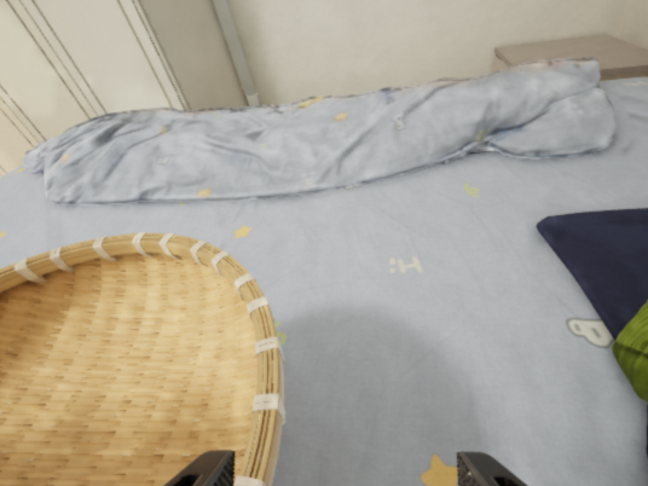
Tell me how much farther the gripper must advance to line up with the spot at column 47, row 262. Roughly is fine. Answer in a sentence.
=> That'd be 16 cm.
How far must the arm move sideways so the gripper is aligned with the spot at column 71, row 340? Roughly is fine. Tell me briefly.
=> Approximately 22 cm left.
From the wrist cam's point of view, where is the spot at column 47, row 262 relative to the gripper's aim, horizontally and vertically? Roughly is fine. Answer in a sentence.
=> I'd say 23 cm left and 5 cm up.
